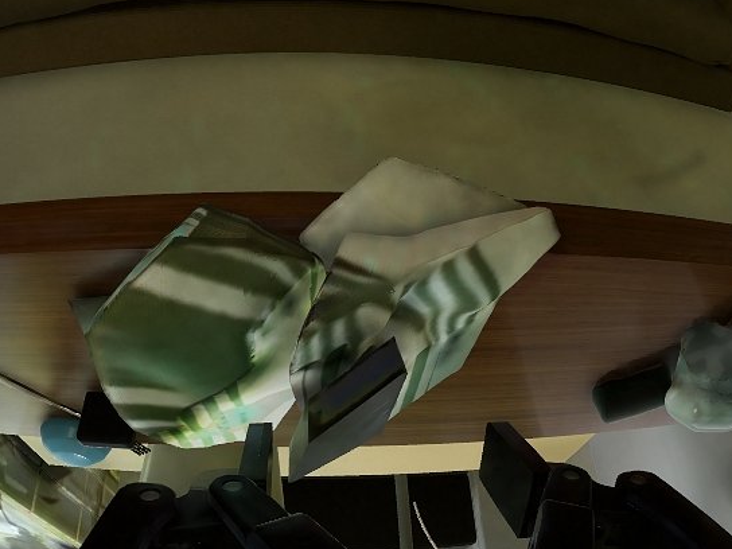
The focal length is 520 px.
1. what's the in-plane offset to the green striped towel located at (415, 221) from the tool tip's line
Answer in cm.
3.1 centimeters right, then 6.9 centimeters up
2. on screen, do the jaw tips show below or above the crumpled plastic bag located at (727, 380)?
below
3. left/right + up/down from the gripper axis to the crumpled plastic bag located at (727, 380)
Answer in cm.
27.3 centimeters right, then 2.6 centimeters down
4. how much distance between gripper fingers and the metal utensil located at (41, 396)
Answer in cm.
31.2 centimeters
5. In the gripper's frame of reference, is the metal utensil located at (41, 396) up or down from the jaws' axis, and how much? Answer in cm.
6.6 centimeters down
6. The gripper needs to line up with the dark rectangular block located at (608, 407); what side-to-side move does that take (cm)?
21.8 centimeters right
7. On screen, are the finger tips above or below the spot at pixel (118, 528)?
above
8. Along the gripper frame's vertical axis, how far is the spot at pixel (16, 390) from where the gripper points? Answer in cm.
6.3 centimeters down
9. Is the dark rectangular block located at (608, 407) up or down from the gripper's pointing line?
down
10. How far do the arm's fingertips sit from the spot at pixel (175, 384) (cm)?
11.1 centimeters
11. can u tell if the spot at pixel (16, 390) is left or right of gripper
left
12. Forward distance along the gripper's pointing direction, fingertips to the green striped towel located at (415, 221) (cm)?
8.8 centimeters
